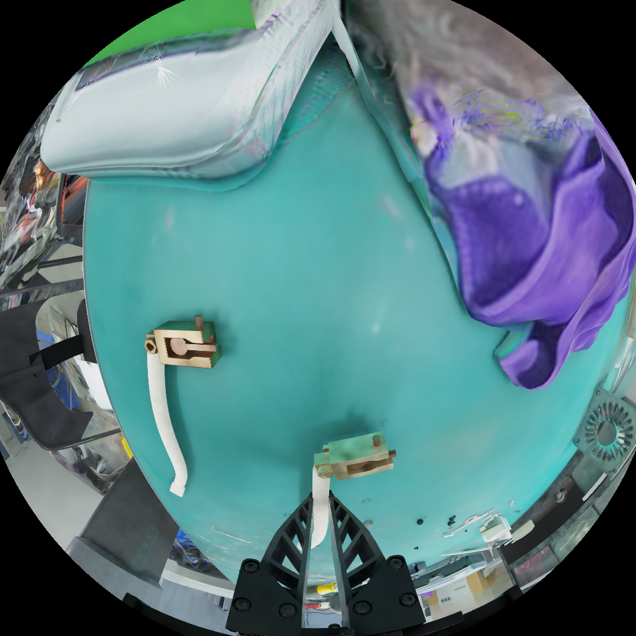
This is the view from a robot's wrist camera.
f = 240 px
The brass block at (350,459) is at a depth of 8.9cm.
As far as I can tell, the spot at (334,468) is 9.1cm from the camera.
The distance from the camera to the spot at (447,184) is 6.8cm.
The z-distance from the camera to the grey plastic case at (190,106) is 3.6cm.
